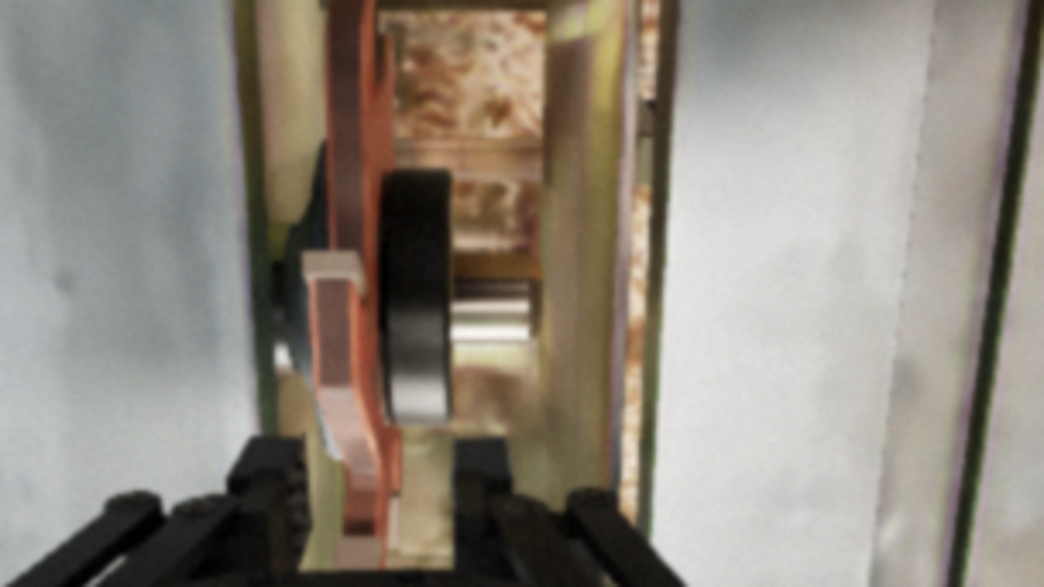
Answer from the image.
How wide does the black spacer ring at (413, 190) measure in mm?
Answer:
17 millimeters
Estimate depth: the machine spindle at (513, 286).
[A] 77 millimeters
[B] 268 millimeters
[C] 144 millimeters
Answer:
B
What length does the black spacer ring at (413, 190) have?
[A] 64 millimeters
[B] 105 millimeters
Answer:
A
